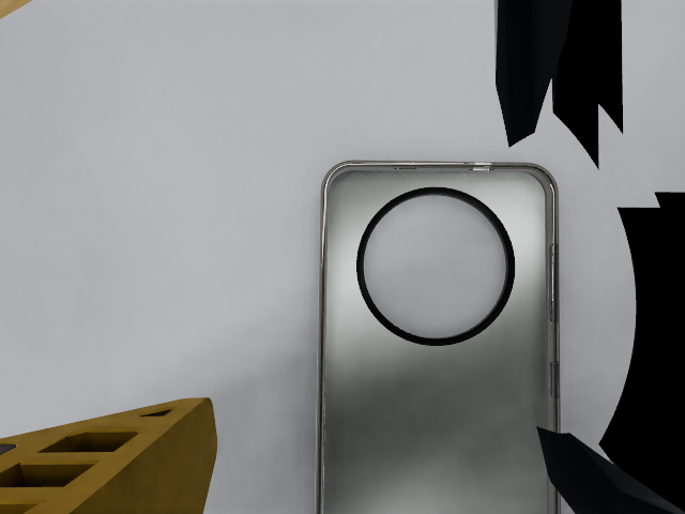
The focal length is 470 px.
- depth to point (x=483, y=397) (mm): 154
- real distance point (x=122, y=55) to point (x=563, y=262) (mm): 168
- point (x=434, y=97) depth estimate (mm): 162
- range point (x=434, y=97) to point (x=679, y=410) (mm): 161
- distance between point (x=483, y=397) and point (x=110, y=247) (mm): 135
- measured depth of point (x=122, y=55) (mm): 168
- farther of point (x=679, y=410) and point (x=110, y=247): point (x=110, y=247)
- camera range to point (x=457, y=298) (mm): 158
